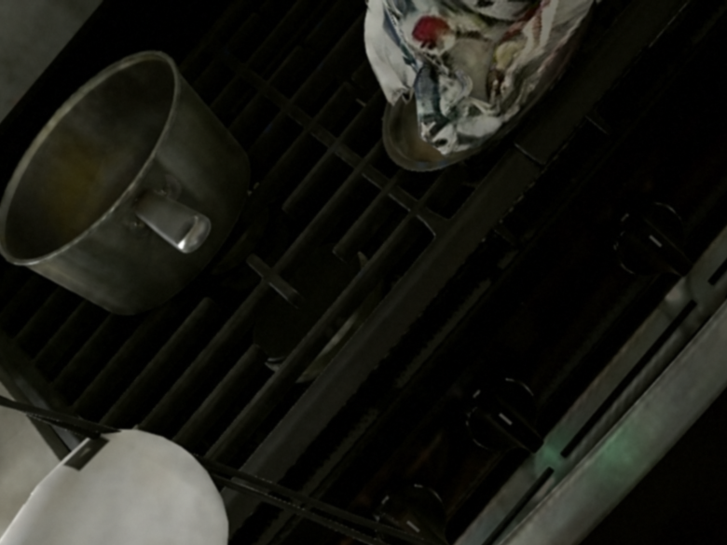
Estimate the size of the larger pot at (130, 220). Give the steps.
Real span ~ 17.4 cm
Opposite edges: (43, 275), (210, 109)
Span in the image = sqrt((210 - 43)**2 + (275 - 109)**2) = 235 px
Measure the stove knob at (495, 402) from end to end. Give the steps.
Real span ~ 5.3 cm
Opposite edges: (490, 374), (506, 450)
Span in the image = sqrt((506 - 490)**2 + (450 - 374)**2) = 78 px
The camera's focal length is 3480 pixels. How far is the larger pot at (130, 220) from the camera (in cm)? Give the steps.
Distance = focal length * real span / span in the image = 3480 * 17.4 / 235 = 257.7 cm
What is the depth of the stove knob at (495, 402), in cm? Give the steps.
Distance = focal length * real span / span in the image = 3480 * 5.3 / 78 = 236.5 cm
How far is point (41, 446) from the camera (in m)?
2.661
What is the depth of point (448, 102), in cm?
233.0
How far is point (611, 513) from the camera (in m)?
2.443
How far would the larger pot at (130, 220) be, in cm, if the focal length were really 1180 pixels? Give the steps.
Distance = focal length * real span / span in the image = 1180 * 17.4 / 235 = 87.4 cm
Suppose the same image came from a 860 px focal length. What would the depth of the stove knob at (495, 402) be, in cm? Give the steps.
Distance = focal length * real span / span in the image = 860 * 5.3 / 78 = 58.4 cm
